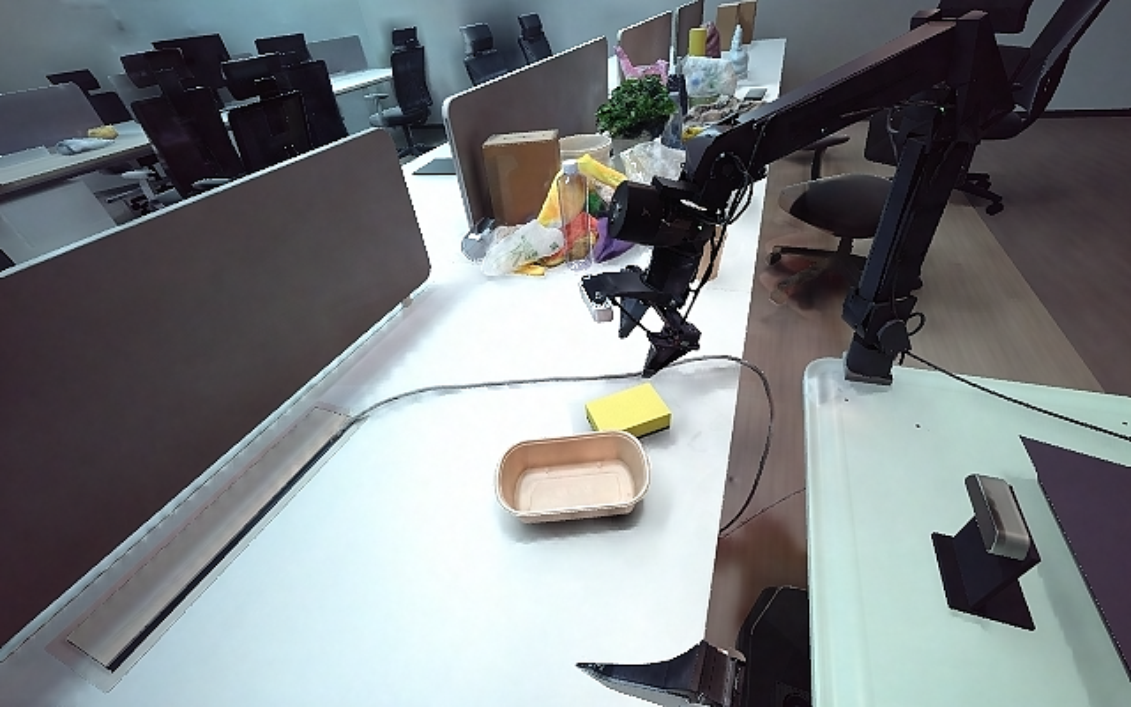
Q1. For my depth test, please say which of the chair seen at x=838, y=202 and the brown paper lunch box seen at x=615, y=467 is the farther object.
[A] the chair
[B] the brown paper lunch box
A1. [A] the chair

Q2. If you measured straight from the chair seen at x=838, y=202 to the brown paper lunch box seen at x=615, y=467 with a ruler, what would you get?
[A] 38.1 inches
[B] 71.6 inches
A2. [B] 71.6 inches

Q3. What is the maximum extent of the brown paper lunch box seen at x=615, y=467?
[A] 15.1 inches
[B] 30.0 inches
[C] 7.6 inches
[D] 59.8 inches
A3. [C] 7.6 inches

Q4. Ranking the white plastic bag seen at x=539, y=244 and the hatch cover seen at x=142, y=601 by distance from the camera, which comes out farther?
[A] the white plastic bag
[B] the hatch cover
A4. [A] the white plastic bag

